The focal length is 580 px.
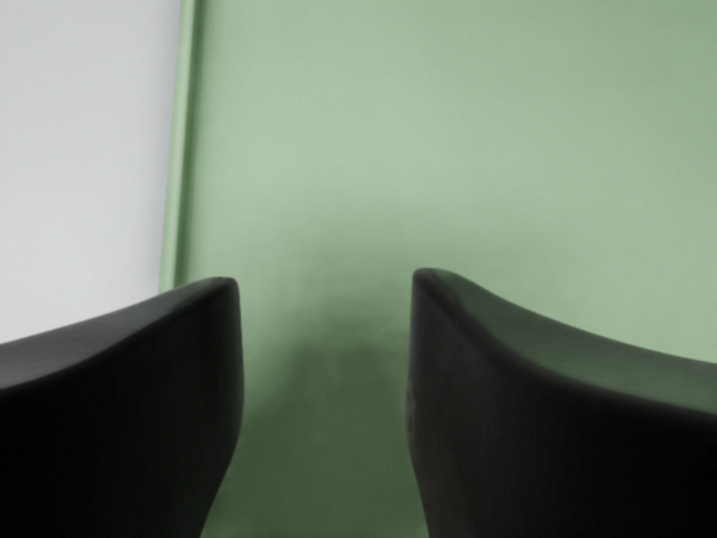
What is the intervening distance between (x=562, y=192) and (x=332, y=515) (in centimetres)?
14.0

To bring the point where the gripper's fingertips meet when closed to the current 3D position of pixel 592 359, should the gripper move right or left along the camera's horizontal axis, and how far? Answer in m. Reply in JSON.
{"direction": "right", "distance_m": 0.021}

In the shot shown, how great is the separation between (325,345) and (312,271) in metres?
0.024

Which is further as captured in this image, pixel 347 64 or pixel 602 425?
pixel 347 64

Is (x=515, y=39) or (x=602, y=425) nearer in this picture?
(x=602, y=425)

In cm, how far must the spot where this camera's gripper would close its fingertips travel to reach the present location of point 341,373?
9.6

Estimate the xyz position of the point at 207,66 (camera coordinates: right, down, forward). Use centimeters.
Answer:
(-4.7, -6.3, 18.1)

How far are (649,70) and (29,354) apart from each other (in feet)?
0.853

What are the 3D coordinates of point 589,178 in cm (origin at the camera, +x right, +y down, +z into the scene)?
(8.9, -3.5, 22.4)

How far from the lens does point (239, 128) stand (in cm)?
18.2

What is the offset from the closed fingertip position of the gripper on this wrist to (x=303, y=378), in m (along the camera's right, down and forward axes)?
(-0.012, 0.024, 0.089)

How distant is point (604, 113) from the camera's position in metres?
0.231

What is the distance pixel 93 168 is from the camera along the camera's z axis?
17.0cm

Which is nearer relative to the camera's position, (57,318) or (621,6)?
(57,318)

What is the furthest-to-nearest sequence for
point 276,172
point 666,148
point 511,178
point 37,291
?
point 666,148 > point 511,178 > point 276,172 > point 37,291

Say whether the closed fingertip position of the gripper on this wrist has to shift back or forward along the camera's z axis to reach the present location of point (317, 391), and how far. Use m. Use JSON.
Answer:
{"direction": "forward", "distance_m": 0.090}

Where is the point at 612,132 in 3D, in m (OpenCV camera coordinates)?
(0.100, -0.054, 0.231)

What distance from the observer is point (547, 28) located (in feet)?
0.745

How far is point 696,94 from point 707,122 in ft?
0.042

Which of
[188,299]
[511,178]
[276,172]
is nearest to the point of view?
[188,299]

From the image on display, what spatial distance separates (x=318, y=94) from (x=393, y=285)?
67 mm

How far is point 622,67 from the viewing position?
0.237m

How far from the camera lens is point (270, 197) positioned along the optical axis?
0.183 meters

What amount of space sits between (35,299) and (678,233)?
23.1 cm

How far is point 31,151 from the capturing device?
16.5cm

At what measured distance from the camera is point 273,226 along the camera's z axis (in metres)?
0.182

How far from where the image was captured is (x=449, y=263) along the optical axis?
7.88 inches
